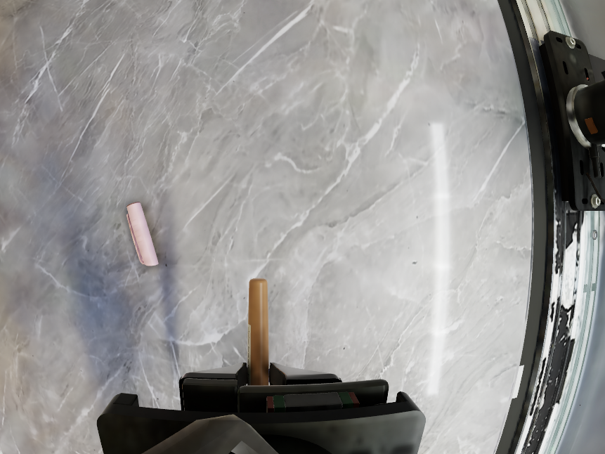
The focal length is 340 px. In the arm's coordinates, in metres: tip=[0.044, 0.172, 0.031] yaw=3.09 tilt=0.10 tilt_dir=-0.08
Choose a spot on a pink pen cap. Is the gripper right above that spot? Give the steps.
Pink pen cap: at (135, 209)
Spot straight below the gripper: (268, 314)
Error right in the picture ≈ -0.119 m
Error up in the picture ≈ 0.093 m
Picture right, in the arm's axes = (cos(yaw), sin(yaw)) = (cos(3.09), sin(3.09)) = (-0.999, 0.052)
Picture up, in the arm's axes = (-sin(yaw), cos(yaw)) = (-0.052, -0.999)
Move = error right * picture right + error up * picture up = -0.119 * (-0.999, 0.052) + 0.093 * (-0.052, -0.999) = (0.114, -0.099) m
Goal = tip + move = (0.044, 0.172) + (0.114, -0.099) = (0.158, 0.073) m
Distance to move = sqrt(0.114^2 + (-0.099)^2) = 0.151 m
Lined up (within 0.02 m)? 0.151 >= 0.02, so no
